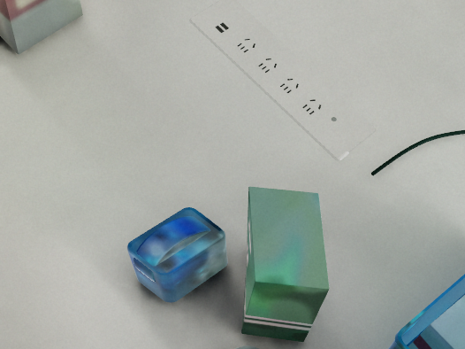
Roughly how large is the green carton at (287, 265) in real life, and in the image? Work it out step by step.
Actual size ≈ 12.8 cm
Edge pixels: (287, 320), (289, 190)
Apparent size = √((289 - 287)² + (320 - 190)²) = 130 px
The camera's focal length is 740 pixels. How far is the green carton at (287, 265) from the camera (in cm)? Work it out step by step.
Depth = focal length · actual size / apparent size = 740 · 12.8 / 130 = 72.9 cm
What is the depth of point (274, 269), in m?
0.68
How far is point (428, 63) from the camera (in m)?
1.00
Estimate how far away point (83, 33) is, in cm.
95.6
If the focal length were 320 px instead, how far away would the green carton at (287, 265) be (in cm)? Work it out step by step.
Depth = focal length · actual size / apparent size = 320 · 12.8 / 130 = 31.5 cm
